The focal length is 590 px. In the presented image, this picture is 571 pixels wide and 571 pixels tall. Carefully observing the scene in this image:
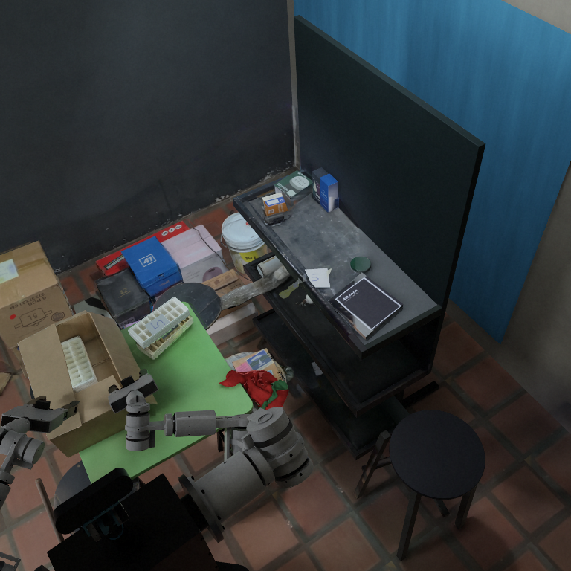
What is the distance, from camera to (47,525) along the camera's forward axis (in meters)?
2.741

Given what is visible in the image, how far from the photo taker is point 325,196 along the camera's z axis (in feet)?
8.016

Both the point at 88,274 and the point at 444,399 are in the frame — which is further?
the point at 88,274

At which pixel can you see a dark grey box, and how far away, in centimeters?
(374, 303), 213.1 centimeters

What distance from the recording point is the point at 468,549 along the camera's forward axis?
101.20 inches

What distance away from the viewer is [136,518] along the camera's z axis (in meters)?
1.288

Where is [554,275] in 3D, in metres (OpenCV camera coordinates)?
(1.138, -0.042, 2.511)

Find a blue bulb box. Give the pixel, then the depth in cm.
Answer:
[330,195], 242.2 cm

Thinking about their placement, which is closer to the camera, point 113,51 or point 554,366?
point 554,366

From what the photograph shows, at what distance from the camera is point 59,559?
124.2 cm

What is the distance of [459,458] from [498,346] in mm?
1107

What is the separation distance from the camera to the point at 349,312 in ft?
6.924

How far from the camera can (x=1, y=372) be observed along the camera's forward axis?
327.6 centimetres

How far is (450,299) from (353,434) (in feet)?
3.383

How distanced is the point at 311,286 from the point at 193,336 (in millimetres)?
629

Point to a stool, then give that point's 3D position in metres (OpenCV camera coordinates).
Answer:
[436, 450], at (0.554, 0.606, 2.172)

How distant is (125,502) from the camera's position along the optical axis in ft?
4.304

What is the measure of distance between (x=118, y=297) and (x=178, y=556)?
214.6 cm

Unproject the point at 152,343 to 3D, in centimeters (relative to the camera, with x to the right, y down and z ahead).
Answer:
(-55.3, 23.9, 245.8)

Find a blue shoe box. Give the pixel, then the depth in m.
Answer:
(144, 257), 3.321 m

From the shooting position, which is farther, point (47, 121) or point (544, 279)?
point (47, 121)

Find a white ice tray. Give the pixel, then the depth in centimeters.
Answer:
[169,308], 251.4 centimeters
